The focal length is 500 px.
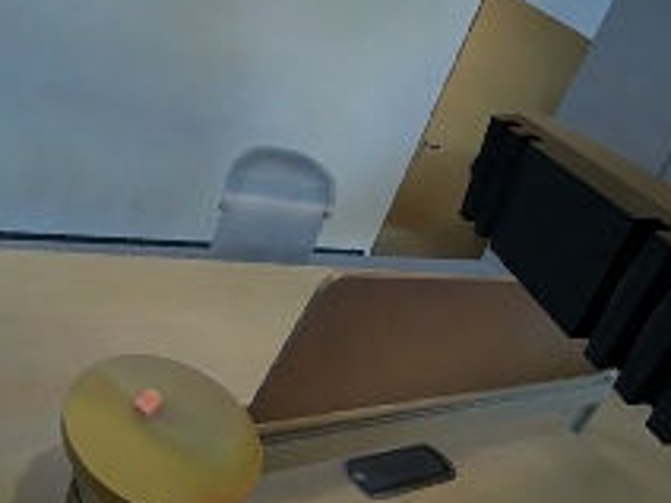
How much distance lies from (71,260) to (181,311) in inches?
9.75

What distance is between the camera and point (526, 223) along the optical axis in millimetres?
71

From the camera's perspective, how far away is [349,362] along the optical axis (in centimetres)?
59.2

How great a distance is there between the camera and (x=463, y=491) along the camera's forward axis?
85.5 centimetres

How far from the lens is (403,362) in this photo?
66.7cm

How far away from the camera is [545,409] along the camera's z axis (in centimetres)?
101.4

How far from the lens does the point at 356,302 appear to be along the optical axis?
0.55 metres

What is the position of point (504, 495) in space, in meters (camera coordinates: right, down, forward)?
(0.200, 0.343, 0.898)

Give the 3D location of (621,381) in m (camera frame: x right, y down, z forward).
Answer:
(0.024, 0.012, 0.062)

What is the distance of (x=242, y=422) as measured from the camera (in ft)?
1.67

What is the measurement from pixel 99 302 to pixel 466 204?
86.9cm

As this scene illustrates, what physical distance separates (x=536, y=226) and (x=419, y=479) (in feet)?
2.71

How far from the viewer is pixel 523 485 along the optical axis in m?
0.94

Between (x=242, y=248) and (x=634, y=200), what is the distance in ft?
5.81
